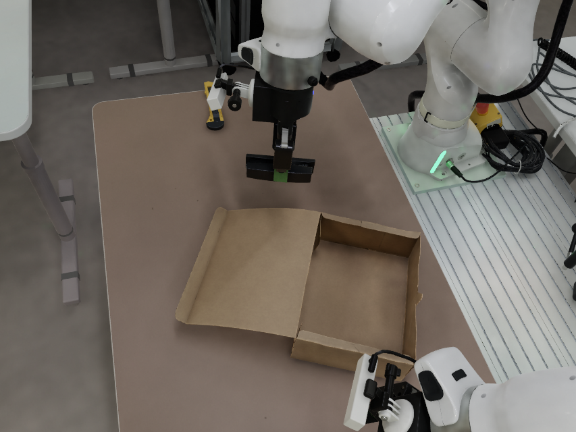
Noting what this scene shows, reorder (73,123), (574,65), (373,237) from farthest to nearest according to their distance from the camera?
(73,123) > (574,65) > (373,237)

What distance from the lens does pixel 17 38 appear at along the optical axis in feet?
4.03

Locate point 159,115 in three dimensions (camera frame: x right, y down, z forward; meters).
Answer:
(-0.279, -0.218, 1.126)

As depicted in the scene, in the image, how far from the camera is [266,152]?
43.03 inches

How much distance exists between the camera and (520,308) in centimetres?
109.1

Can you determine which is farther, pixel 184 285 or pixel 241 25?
pixel 241 25

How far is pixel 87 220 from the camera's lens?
1.98 meters

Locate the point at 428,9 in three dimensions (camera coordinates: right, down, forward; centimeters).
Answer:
(17.4, -25.6, 63.7)

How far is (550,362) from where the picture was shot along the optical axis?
40.52 inches

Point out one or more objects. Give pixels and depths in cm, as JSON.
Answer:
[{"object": "brown cardboard box", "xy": [252, 255], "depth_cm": 86.7}]

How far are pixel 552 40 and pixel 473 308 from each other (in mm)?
571

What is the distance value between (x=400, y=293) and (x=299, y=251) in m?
0.21

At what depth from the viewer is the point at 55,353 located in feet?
5.54

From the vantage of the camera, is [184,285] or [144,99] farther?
[144,99]

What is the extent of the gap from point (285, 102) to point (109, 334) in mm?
1292

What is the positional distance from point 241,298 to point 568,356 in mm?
695

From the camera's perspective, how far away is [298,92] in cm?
73.4

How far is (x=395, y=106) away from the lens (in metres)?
2.49
